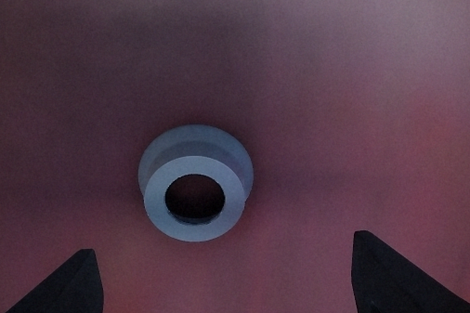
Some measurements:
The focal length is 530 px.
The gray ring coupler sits 2.2 inches from the gripper's fingertips.
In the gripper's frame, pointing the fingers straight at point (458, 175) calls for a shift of 3.2 inches to the right and 0.9 inches down.
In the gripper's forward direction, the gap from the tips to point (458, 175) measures 2.4 inches.
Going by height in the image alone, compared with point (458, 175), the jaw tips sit lower.
